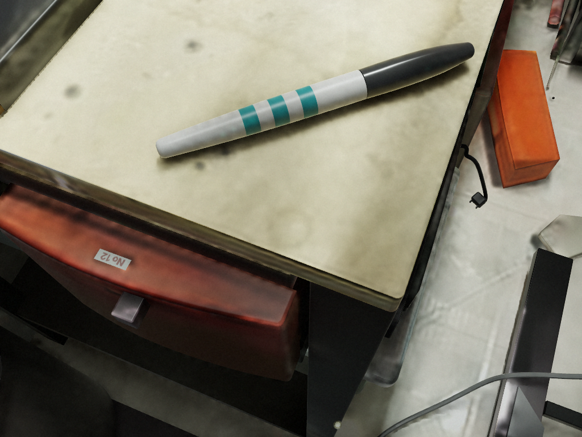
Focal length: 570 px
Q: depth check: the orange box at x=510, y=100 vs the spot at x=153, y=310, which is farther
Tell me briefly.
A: The orange box at x=510, y=100 is further away.
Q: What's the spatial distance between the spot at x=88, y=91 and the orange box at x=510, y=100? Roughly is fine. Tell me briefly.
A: Just about 118 centimeters.
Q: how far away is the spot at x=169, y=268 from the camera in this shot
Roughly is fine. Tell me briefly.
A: Roughly 24 centimeters from the viewpoint.
